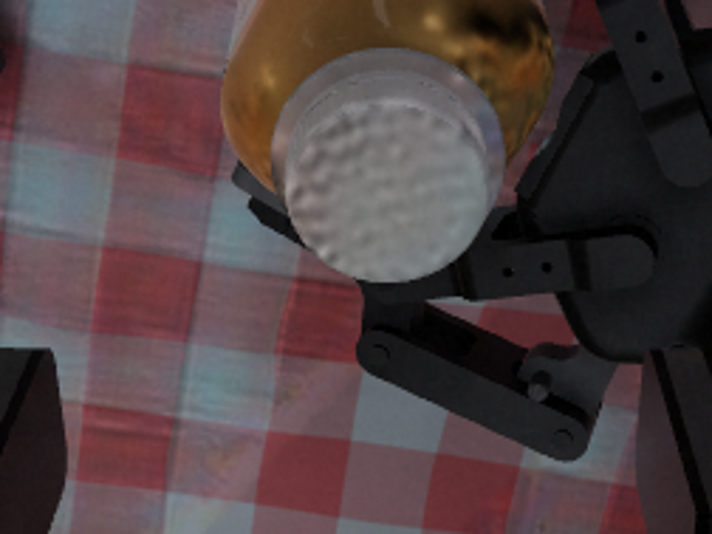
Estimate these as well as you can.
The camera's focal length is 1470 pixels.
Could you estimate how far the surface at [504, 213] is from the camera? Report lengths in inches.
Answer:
13.8
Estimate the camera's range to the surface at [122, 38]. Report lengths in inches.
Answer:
17.1
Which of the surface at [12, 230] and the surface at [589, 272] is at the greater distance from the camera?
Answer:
surface at [12, 230]
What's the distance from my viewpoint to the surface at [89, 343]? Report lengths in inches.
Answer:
19.0
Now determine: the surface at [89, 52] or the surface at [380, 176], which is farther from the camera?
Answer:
surface at [89, 52]
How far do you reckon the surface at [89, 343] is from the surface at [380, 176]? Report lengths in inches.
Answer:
10.0
